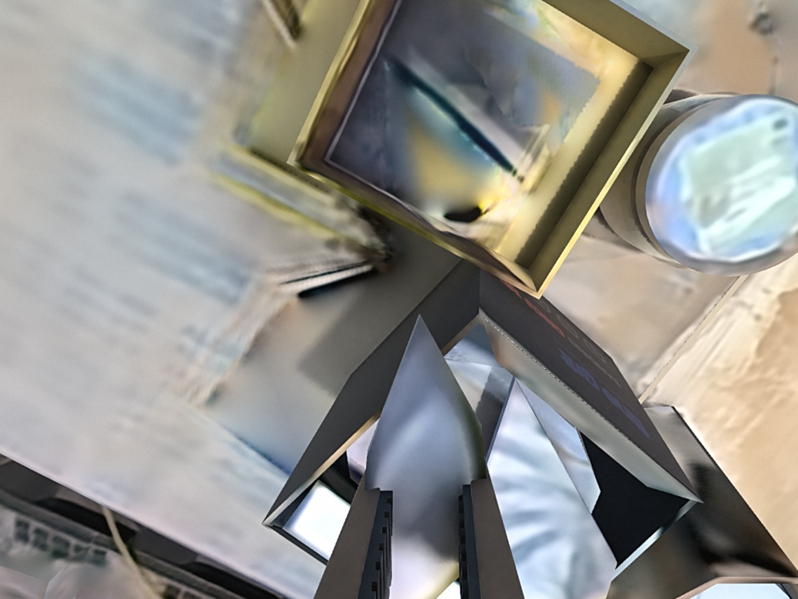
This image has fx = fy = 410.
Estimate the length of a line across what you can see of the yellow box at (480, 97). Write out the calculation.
Real size ≈ 13.9 cm
Edges: (352, 18), (614, 180)
Size in pixels = √((614 - 352)² + (180 - 18)²) = 308 px
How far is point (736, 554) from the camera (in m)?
0.17
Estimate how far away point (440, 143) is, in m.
0.23
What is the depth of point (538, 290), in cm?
19.9
